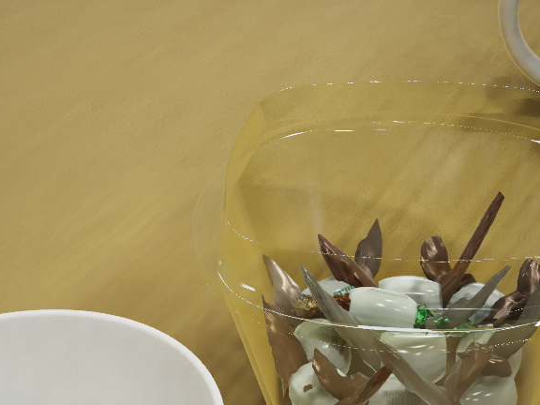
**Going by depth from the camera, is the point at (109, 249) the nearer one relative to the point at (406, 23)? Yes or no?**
Yes.

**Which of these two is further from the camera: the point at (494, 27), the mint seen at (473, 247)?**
The point at (494, 27).

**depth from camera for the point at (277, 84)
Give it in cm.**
Approx. 64.5 centimetres.

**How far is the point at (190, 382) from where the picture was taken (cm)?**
Approx. 28.8 centimetres.

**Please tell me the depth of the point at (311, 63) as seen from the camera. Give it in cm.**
Approx. 66.3 centimetres.

